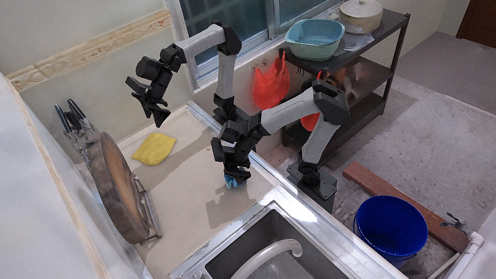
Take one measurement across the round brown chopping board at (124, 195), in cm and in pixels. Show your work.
Real span ~ 34.5 cm
Edge pixels: (98, 133), (144, 241)
Span in pixels = sqrt((144 - 98)**2 + (241 - 133)**2) = 117 px
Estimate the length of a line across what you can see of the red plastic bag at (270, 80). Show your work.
Real span ~ 21.6 cm
Edge pixels: (252, 85), (289, 77)
Span in pixels = sqrt((289 - 252)**2 + (85 - 77)**2) = 38 px
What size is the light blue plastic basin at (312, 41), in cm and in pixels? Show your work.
Real span ~ 29.7 cm
Edge pixels: (284, 38), (341, 38)
Span in pixels = 341 - 284 = 57 px
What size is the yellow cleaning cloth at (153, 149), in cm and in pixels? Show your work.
Real span ~ 16.2 cm
Edge pixels: (143, 163), (166, 135)
Span in pixels = sqrt((166 - 143)**2 + (163 - 135)**2) = 36 px
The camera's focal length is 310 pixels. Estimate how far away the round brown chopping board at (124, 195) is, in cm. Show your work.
Depth = focal length * real span / span in pixels = 310 * 34.5 / 117 = 91.4 cm
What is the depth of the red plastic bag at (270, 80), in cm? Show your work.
Depth = focal length * real span / span in pixels = 310 * 21.6 / 38 = 176.2 cm
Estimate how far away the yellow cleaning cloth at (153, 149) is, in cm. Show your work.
Depth = focal length * real span / span in pixels = 310 * 16.2 / 36 = 139.5 cm
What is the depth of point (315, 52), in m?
1.668
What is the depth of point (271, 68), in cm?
184.8
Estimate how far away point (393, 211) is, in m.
1.618
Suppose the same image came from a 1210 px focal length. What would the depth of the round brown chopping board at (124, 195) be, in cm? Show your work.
Depth = focal length * real span / span in pixels = 1210 * 34.5 / 117 = 356.8 cm
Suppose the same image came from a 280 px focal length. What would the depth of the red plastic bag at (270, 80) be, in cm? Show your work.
Depth = focal length * real span / span in pixels = 280 * 21.6 / 38 = 159.2 cm
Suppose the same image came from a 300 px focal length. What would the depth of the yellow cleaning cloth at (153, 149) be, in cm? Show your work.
Depth = focal length * real span / span in pixels = 300 * 16.2 / 36 = 135.0 cm
